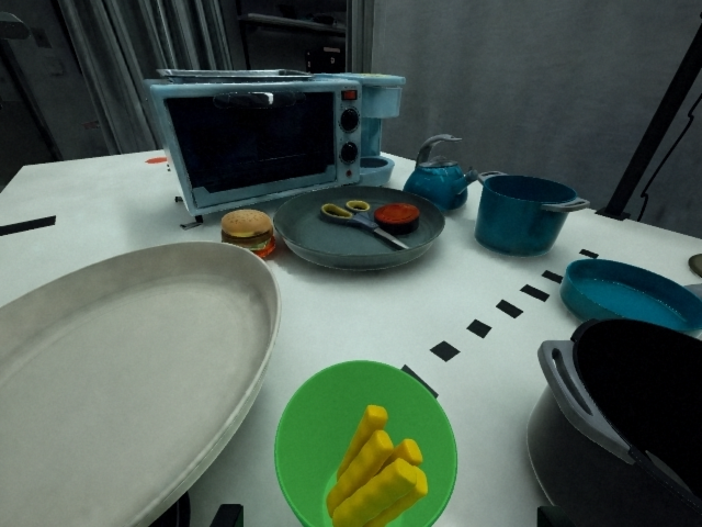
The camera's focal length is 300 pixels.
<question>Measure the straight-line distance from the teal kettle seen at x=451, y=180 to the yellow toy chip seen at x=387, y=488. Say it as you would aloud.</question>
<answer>four hundred seventy-two millimetres</answer>
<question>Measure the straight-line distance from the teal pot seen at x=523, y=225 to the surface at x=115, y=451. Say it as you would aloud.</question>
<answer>four hundred thirty-seven millimetres</answer>
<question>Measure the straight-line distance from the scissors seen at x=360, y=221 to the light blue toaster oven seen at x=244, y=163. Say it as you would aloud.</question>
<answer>two hundred three millimetres</answer>
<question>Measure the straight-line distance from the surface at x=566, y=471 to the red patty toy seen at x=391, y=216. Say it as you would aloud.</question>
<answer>three hundred fifty-five millimetres</answer>
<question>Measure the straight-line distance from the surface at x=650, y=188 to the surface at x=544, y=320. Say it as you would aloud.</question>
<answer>six hundred fifty-eight millimetres</answer>
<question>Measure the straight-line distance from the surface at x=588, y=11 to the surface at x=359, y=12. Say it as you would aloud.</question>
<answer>eight hundred forty-four millimetres</answer>
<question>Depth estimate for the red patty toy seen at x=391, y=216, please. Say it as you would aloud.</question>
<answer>four hundred fifty-four millimetres</answer>
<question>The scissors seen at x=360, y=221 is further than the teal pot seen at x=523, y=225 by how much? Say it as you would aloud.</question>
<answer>eighty-nine millimetres</answer>
